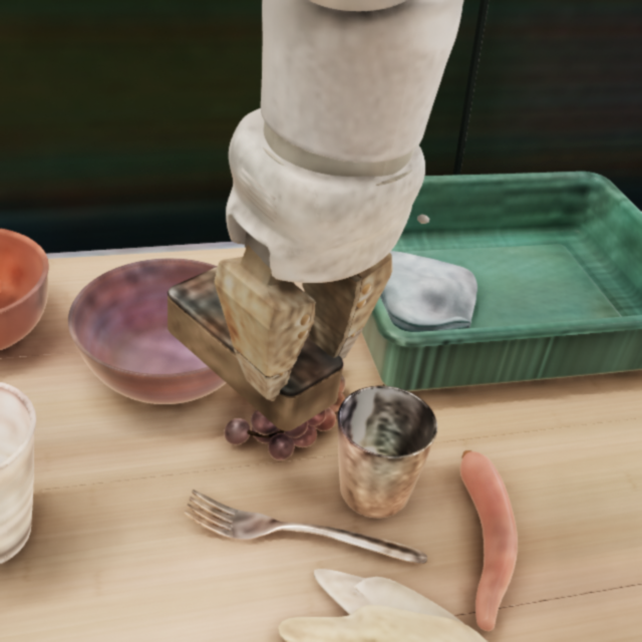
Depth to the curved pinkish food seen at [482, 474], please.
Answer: I'd say 23.4 inches.
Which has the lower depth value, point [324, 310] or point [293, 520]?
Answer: Point [324, 310], I think.
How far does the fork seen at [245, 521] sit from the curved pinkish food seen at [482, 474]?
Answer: About 7.0 inches, straight-line.
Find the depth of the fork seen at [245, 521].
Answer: About 22.5 inches from the camera.
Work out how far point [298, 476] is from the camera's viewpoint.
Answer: The depth is 24.1 inches.
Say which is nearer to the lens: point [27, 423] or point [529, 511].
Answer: Going with point [27, 423].
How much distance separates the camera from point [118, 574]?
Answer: 21.0 inches or so.
